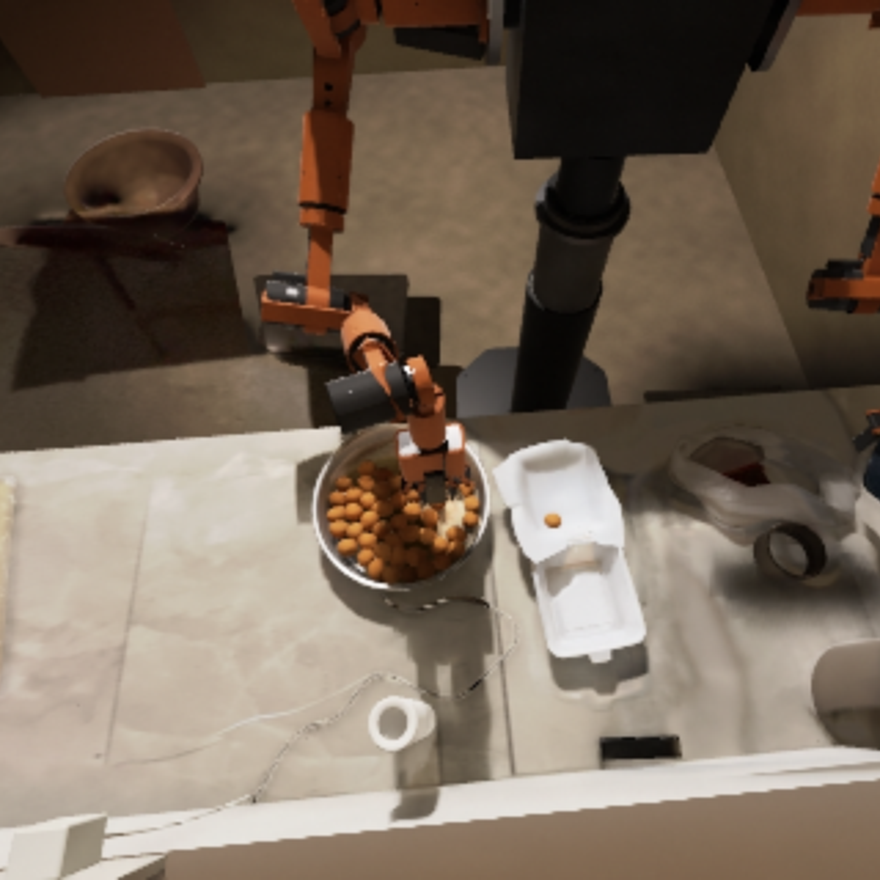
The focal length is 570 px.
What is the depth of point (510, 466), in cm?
87.8
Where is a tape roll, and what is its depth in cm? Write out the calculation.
Position in the image: (807, 532)
Opposite edges: (759, 568), (818, 538)
Apparent size = sqrt((818 - 759)^2 + (568 - 538)^2) = 66 px
Actual size: about 9.7 cm
Distance from the camera = focal length * actual size / apparent size = 570 * 9.7 / 66 = 83.8 cm
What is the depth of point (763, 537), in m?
0.854
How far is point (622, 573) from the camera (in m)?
0.822
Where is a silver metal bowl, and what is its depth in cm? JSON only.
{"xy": [350, 444], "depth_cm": 90.4}
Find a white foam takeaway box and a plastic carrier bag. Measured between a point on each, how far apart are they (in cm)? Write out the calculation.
White foam takeaway box: pixel (603, 617), depth: about 83.3 cm
Plastic carrier bag: pixel (831, 493), depth: about 86.1 cm
Gap across the image: about 39.5 cm
Depth gap = 86.1 - 83.3 = 2.8 cm
Total distance = sqrt(gap across the image^2 + depth gap^2) = sqrt(39.5^2 + 2.8^2) = 39.6 cm
